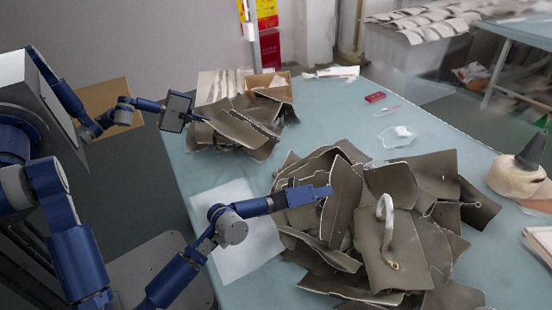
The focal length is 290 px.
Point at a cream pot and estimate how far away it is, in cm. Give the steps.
Location: (512, 182)
Endpoints: (507, 197), (520, 165)
Size in pixels = √((520 - 507)² + (197 - 165)²) = 35 px
Real size ≈ 11.4 cm
Depth = focal length × real size / size in pixels = 290 × 11.4 / 35 = 94.5 cm
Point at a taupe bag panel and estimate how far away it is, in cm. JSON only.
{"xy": [343, 184], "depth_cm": 91.3}
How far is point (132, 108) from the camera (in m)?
1.011
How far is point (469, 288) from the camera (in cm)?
71.7
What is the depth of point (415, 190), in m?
0.889
